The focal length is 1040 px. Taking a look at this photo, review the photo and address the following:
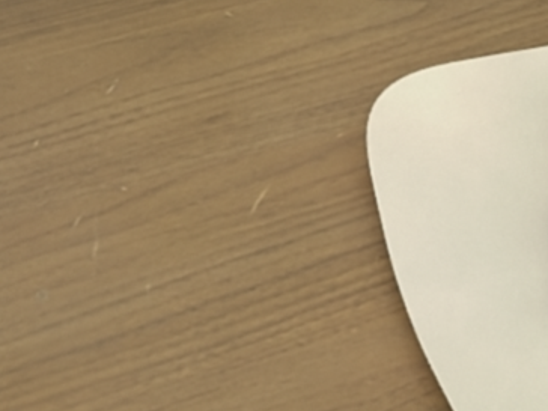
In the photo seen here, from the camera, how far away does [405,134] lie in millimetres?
422

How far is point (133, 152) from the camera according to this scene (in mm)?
443

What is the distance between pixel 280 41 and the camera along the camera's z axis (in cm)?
47.7

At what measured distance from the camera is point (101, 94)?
0.460 m

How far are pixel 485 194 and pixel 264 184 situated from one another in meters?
0.091

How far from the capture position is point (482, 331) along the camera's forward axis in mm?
381

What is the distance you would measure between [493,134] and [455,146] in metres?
0.019

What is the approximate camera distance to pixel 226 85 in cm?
46.3

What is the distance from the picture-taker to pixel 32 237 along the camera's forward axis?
1.378 feet

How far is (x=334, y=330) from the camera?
0.396m

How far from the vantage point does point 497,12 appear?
0.488 m

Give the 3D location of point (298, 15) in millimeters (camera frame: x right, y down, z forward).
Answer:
(12, -89, 486)

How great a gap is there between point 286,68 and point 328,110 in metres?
0.030

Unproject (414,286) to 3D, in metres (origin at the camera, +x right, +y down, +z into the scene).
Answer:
(0.053, 0.031, 0.387)

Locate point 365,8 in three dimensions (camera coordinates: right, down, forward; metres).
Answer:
(0.043, -0.093, 0.489)

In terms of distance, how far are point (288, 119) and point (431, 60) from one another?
0.243 ft
